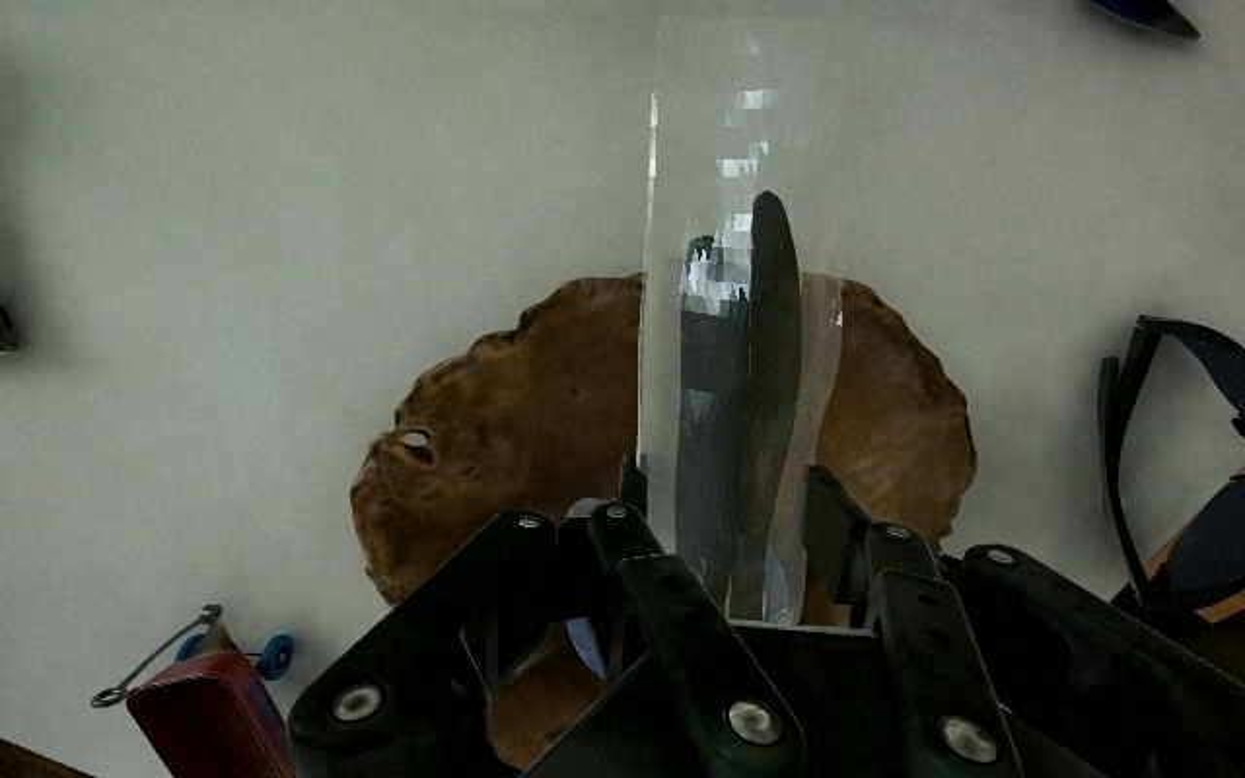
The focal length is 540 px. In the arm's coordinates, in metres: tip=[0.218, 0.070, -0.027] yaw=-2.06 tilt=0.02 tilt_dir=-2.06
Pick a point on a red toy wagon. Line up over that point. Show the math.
Red toy wagon: pixel (222, 732)
Going straight down, the gripper lands at: (694, 417)
Gap right in the picture ≈ -0.216 m
Gap up in the picture ≈ -0.179 m
Picture right, in the arm's axes = (cos(yaw), sin(yaw)) = (cos(-2.06), sin(-2.06)) = (-0.470, -0.883)
Picture up, in the arm's axes = (-sin(yaw), cos(yaw)) = (0.883, -0.470)
Move = gap right × picture right + gap up × picture up = -0.216 × (-0.470, -0.883) + (-0.179) × (0.883, -0.470) = (-0.057, 0.275) m
Target = tip + move = (0.218, 0.070) + (-0.057, 0.275) = (0.161, 0.345) m
Distance to move = √((-0.057)² + 0.275²) = 0.281 m
Lined up already (within 0.02 m)? 0.281 ≥ 0.02, so no
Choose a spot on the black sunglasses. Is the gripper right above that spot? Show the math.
Black sunglasses: pixel (1191, 570)
Going straight down, the gripper lands at: (694, 417)
Gap right in the picture ≈ 0.238 m
Gap up in the picture ≈ -0.060 m
Picture right, in the arm's axes = (cos(yaw), sin(yaw)) = (cos(-2.06), sin(-2.06)) = (-0.470, -0.883)
Picture up, in the arm's axes = (-sin(yaw), cos(yaw)) = (0.883, -0.470)
Move = gap right × picture right + gap up × picture up = 0.238 × (-0.470, -0.883) + (-0.060) × (0.883, -0.470) = (-0.165, -0.182) m
Target = tip + move = (0.218, 0.070) + (-0.165, -0.182) = (0.053, -0.112) m
Distance to move = √((-0.165)² + (-0.182)²) = 0.246 m
Lined up (within 0.02 m)? 0.246 ≥ 0.02, so no
